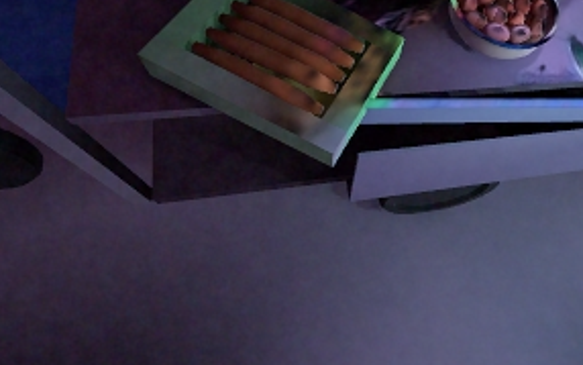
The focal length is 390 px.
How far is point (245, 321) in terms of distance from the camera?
1702 mm

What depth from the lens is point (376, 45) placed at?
0.75 meters

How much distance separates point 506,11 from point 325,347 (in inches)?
55.46

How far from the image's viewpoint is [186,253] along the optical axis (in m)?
1.83

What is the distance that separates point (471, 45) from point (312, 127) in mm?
416

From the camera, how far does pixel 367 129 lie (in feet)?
3.83

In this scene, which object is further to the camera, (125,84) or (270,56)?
(125,84)

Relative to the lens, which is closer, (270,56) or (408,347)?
(270,56)

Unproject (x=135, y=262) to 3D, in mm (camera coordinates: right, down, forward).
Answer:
(-573, 327, 1836)

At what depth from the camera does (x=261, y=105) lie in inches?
28.31

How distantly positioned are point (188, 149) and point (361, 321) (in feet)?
3.29

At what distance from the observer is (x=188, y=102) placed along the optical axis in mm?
802

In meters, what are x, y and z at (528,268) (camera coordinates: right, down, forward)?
(1.149, 0.424, 1.630)

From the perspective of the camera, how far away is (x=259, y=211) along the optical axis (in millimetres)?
1864

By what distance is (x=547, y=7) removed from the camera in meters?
0.77

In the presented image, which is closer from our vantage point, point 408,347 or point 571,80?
point 571,80

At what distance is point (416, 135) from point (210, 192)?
24.00 inches
